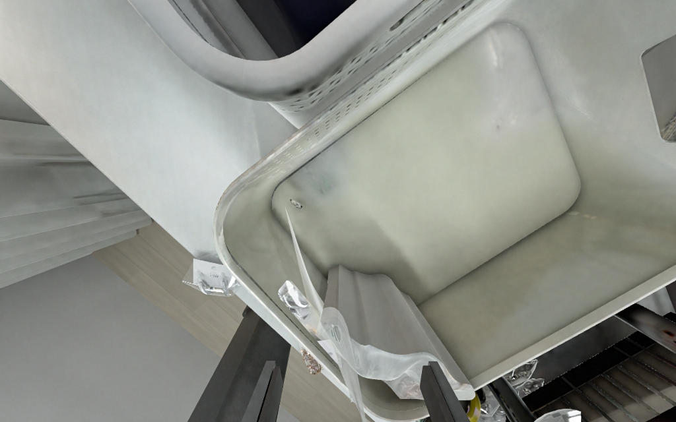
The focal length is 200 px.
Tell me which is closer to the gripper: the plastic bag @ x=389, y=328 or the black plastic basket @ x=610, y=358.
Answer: The plastic bag.
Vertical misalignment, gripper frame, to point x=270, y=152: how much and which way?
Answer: 10.1 centimetres up.
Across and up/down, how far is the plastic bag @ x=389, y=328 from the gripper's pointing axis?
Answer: 4.1 centimetres to the right, then 5.2 centimetres down.
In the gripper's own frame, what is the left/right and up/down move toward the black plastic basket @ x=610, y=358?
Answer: 32.8 centimetres to the right, then 14.1 centimetres down.
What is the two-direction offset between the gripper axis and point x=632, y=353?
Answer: 34.4 centimetres to the right, then 12.8 centimetres down.
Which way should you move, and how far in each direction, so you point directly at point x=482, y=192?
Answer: 17.8 centimetres to the right, then 5.4 centimetres up.
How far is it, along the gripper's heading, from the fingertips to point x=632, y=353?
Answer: 11.4 centimetres.
